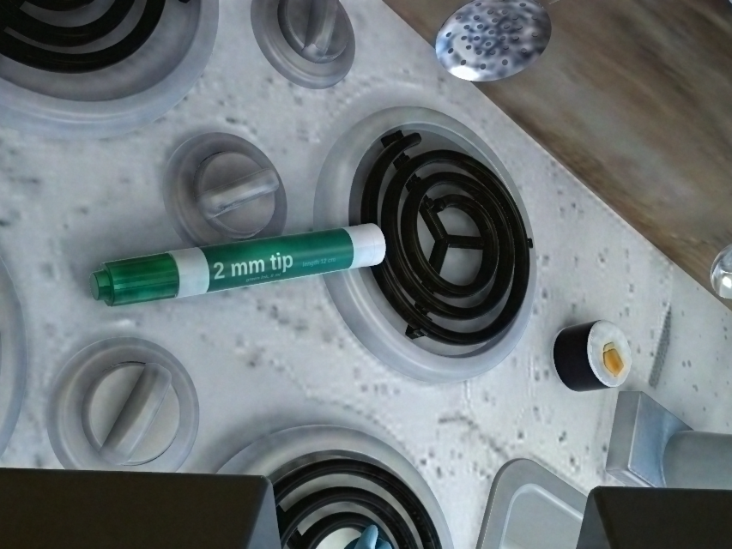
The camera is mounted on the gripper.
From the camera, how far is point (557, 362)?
approx. 45.2 cm

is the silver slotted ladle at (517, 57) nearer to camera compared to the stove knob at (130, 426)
no

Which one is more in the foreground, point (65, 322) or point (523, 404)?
point (65, 322)

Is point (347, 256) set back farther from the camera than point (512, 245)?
no

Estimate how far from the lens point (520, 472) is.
approx. 42.4 cm

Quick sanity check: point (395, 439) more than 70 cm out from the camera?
no

